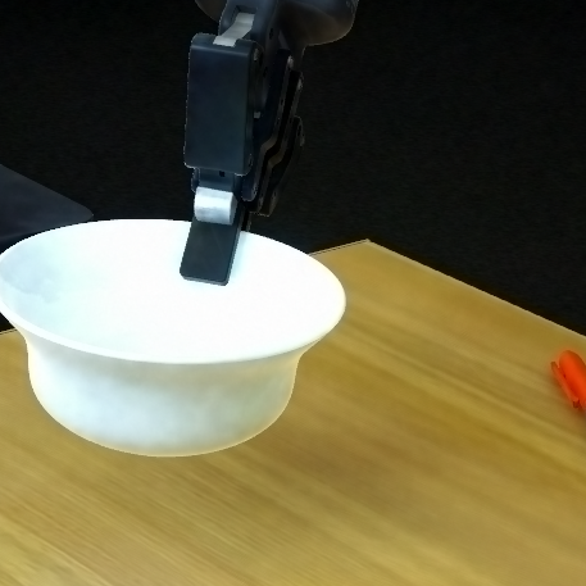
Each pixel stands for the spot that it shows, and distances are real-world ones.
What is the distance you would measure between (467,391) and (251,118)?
218 mm

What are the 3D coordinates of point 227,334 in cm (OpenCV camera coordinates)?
(-2.8, 1.8, 115.4)

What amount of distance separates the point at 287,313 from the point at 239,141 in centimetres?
7.6

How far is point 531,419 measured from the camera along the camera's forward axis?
1256mm

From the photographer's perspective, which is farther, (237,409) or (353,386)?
(353,386)

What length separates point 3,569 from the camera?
107.2 cm

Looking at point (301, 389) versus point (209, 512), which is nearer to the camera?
point (209, 512)

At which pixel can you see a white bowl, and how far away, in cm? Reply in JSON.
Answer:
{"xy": [180, 396], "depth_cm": 105.5}

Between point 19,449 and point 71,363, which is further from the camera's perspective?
point 19,449

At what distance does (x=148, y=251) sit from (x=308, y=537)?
0.474 feet

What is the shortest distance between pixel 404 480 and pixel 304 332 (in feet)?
0.369

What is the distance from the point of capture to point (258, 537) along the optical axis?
1118 millimetres

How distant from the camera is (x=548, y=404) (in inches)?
50.20

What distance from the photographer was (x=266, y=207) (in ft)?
3.896

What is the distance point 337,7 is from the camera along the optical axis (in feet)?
3.821

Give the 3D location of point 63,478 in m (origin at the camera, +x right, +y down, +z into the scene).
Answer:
(-0.100, 0.081, 1.155)

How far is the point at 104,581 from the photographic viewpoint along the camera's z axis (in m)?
1.071

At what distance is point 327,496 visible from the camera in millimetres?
1160
